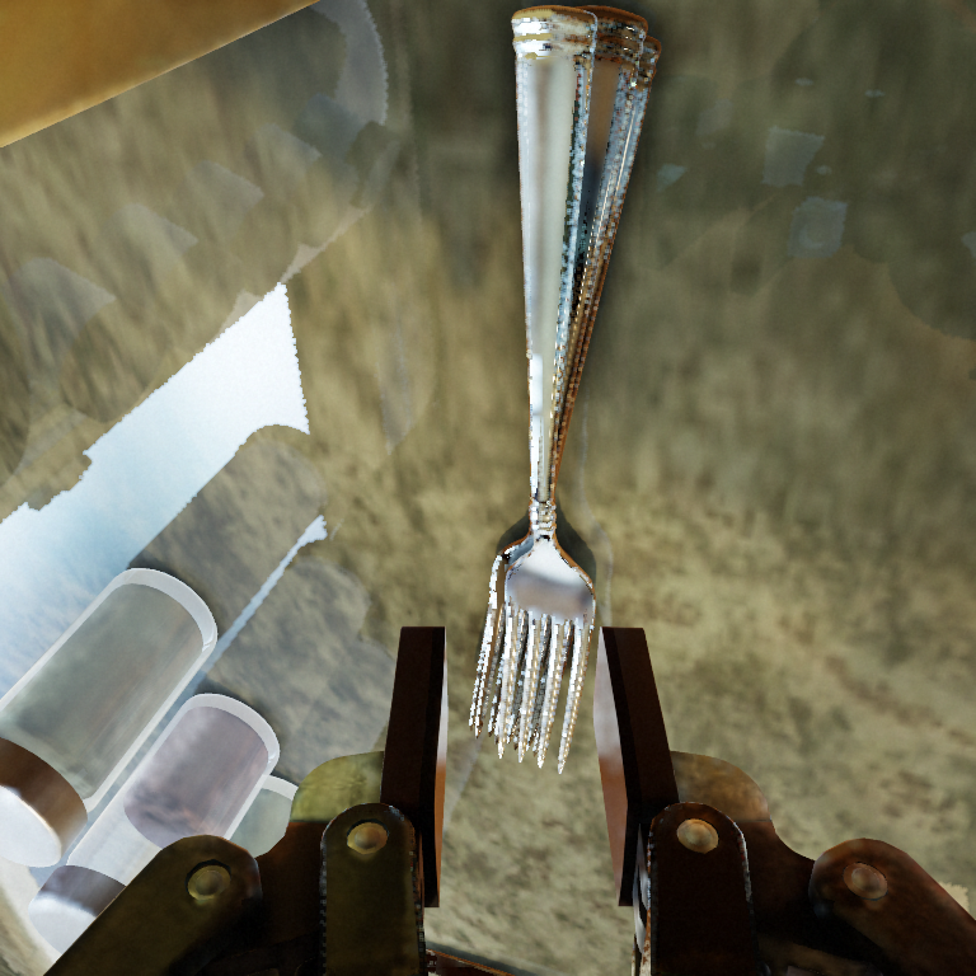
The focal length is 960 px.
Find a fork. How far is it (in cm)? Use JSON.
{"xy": [545, 134], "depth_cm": 18.8}
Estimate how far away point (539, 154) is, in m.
0.190
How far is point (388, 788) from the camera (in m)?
0.126
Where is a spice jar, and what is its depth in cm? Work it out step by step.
Position in the image: (155, 648)
Edges: (62, 633), (161, 719)
Span in the image = √((161 - 62)² + (719 - 633)²) = 131 px
Actual span ≈ 4.1 cm
Distance from the camera = focal length · actual span / span in the image = 960 · 4.1 / 131 = 30.0 cm
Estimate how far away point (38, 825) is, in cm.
26.3
